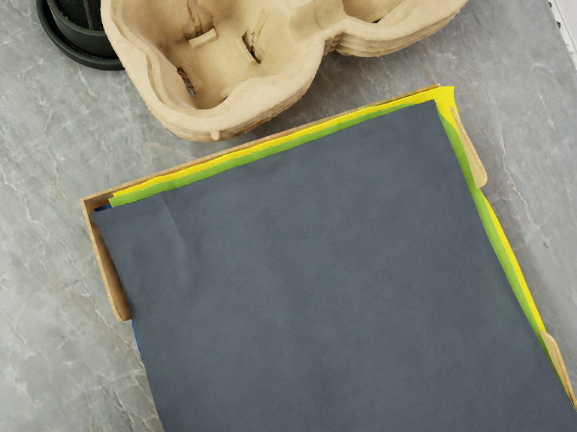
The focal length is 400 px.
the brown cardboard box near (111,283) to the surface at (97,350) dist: 2.8in.
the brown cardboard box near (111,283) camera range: 7.7in.
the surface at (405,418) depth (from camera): 8.1in.
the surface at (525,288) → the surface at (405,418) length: 4.0in.
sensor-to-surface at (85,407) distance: 9.3in.
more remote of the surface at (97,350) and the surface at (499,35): The surface at (499,35).
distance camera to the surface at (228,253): 8.3in.
